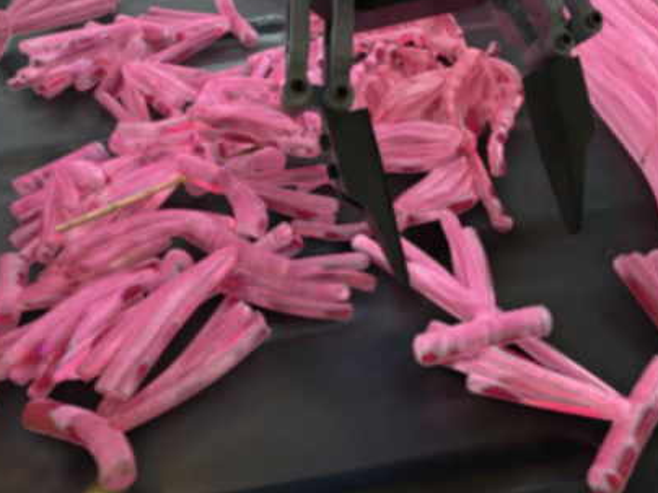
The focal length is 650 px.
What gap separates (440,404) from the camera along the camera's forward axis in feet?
0.865

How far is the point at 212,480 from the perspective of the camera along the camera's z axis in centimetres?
25.4

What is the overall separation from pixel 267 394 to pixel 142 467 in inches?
2.19

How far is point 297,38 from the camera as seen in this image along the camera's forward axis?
0.199 m

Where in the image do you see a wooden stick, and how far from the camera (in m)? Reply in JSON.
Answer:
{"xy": [118, 205], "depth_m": 0.312}

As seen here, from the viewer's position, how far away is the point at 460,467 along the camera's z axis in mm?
244

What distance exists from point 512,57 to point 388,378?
26.3cm

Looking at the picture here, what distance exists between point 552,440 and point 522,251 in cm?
10.5

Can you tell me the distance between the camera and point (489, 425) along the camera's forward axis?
0.254 meters

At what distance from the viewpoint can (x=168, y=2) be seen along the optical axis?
0.538m

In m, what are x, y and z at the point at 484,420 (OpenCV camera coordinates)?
(0.063, 0.071, 0.256)

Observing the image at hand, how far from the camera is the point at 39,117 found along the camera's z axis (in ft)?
1.449

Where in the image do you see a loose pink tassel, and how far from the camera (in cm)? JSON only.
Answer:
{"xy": [142, 331], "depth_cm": 26.2}

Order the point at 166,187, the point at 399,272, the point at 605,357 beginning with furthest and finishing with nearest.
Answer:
1. the point at 166,187
2. the point at 605,357
3. the point at 399,272

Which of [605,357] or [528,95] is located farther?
[605,357]

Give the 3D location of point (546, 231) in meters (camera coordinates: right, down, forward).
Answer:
(0.112, -0.007, 0.326)

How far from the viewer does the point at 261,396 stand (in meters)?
0.277

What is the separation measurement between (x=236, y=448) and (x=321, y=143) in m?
0.128

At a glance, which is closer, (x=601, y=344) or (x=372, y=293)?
(x=601, y=344)
